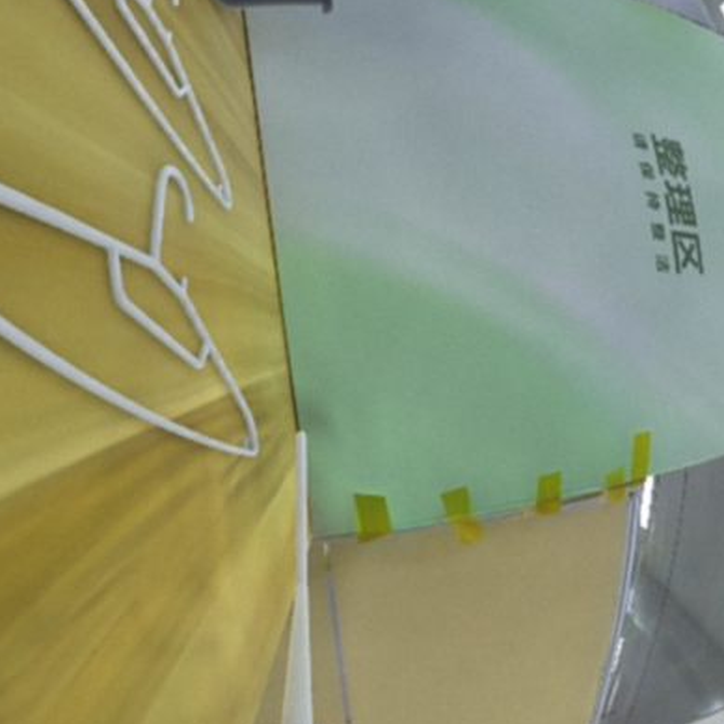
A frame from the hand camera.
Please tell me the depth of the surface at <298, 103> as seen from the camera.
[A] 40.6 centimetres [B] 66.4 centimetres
B
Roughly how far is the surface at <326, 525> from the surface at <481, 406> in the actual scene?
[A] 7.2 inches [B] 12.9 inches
B
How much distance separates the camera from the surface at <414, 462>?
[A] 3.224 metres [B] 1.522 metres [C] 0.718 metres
C
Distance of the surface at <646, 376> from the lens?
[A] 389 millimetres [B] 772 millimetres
B
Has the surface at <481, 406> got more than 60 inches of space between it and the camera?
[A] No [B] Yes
A
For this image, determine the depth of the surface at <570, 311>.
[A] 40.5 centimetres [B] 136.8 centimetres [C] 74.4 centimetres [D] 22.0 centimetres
C
